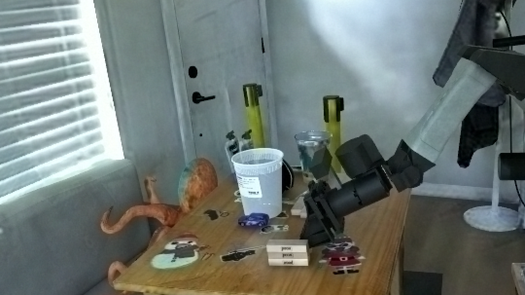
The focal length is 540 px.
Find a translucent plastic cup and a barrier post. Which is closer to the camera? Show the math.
Translucent plastic cup: pixel (267, 169), depth ≈ 116.5 cm
Barrier post: pixel (252, 94), depth ≈ 255.1 cm
Depths: 116.5 < 255.1
Answer: translucent plastic cup
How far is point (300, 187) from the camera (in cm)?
138.6
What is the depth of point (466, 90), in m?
0.926
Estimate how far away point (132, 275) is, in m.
1.022
